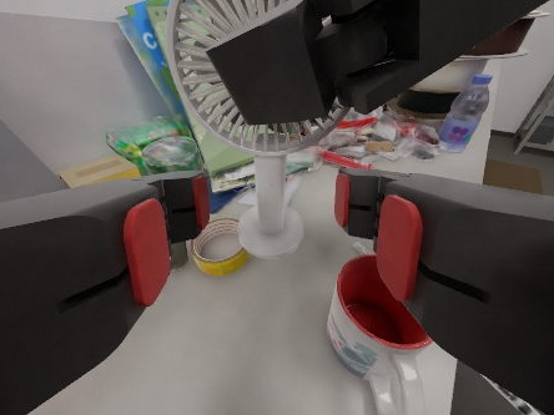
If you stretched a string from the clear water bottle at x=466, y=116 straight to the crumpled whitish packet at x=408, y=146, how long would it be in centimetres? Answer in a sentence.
Between the clear water bottle at x=466, y=116 and the crumpled whitish packet at x=408, y=146, the distance is 11.9cm.
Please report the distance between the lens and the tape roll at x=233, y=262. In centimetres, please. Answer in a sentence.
Relative to the camera, the tape roll at x=233, y=262 sits at a depth of 30.4cm.
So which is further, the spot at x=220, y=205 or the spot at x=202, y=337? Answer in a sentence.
Of the two, the spot at x=220, y=205 and the spot at x=202, y=337, the farther is the spot at x=220, y=205.
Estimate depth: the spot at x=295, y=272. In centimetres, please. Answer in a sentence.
The distance from the camera to the spot at x=295, y=272 is 31.3cm.
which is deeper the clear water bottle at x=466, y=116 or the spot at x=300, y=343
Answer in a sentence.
From the camera's viewpoint, the farther of the clear water bottle at x=466, y=116 and the spot at x=300, y=343 is the clear water bottle at x=466, y=116.
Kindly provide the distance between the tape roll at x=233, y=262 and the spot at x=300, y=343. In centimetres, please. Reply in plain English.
Straight-line distance, the tape roll at x=233, y=262 to the spot at x=300, y=343: 12.6cm.
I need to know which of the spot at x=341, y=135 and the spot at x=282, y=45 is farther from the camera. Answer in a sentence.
Measured from the camera, the farther of the spot at x=341, y=135 and the spot at x=282, y=45 is the spot at x=341, y=135.
